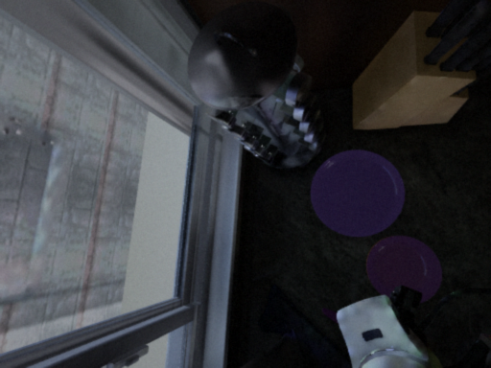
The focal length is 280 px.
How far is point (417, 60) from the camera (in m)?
0.419
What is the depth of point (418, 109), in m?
0.523
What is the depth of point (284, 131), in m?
0.537
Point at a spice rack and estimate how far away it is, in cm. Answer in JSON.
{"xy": [237, 48], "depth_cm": 38.7}
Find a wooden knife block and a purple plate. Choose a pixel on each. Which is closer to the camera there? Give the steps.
Wooden knife block: pixel (438, 81), depth ≈ 42.9 cm
Purple plate: pixel (350, 178), depth ≈ 62.7 cm
Compare the depths: 42.9 < 62.7
Answer: wooden knife block
